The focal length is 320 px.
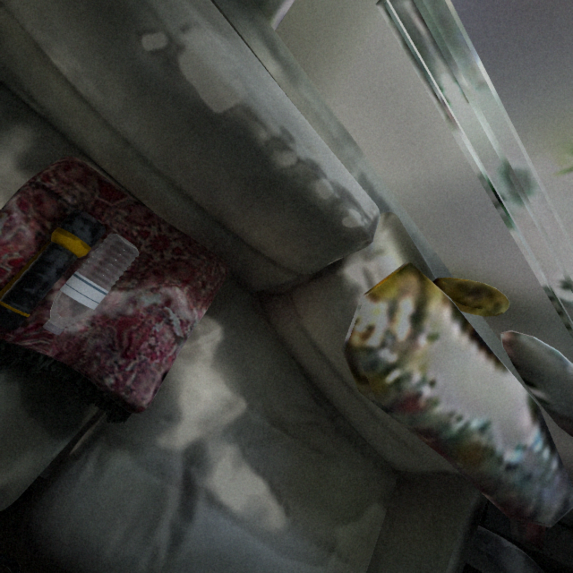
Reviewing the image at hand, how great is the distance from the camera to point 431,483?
105.7 centimetres

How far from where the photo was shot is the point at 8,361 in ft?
1.784

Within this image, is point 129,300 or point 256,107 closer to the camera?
point 256,107

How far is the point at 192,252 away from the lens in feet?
2.177

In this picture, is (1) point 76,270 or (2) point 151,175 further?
(2) point 151,175

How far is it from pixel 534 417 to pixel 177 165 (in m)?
0.866

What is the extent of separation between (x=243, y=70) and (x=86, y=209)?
37.2cm

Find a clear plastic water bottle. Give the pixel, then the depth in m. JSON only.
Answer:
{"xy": [119, 249], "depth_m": 0.558}

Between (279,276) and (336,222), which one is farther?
(279,276)

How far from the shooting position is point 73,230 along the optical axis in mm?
532

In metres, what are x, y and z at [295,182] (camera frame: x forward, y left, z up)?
(0.537, -0.016, 0.177)

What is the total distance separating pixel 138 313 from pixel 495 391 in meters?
0.684

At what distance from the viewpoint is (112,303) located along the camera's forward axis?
1.924 ft

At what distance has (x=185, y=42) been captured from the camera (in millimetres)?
453

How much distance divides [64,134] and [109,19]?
0.313 meters

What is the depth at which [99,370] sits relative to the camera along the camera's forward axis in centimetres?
53.3

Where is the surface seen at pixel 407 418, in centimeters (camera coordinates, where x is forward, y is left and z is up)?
(56.2, -21.6, -23.5)
